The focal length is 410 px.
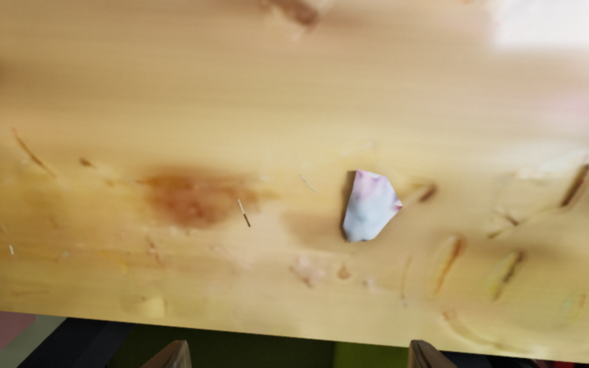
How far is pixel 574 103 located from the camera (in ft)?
0.734

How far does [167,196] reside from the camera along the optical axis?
9.82 inches

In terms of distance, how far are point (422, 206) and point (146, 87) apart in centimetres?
17.3

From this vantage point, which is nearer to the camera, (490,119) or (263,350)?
(490,119)

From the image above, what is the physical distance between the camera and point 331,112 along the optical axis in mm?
232

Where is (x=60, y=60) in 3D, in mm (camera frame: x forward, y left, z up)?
(232, 132, 70)

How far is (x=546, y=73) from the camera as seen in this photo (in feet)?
0.724

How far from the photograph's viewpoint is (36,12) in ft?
0.740

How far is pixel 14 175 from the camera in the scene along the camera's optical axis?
9.87 inches

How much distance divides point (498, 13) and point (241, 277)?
209 mm

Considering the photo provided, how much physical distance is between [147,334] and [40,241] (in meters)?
0.405

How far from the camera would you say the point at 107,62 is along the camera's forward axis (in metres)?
0.231

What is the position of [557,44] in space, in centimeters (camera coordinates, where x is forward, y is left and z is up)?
(21.7, -13.9, 7.3)

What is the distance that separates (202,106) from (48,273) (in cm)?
15.2

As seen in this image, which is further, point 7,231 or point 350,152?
point 7,231

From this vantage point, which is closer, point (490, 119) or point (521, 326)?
point (490, 119)

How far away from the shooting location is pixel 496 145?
23.2 centimetres

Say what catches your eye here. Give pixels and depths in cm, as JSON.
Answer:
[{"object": "small white scrap", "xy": [364, 211], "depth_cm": 23.4}]
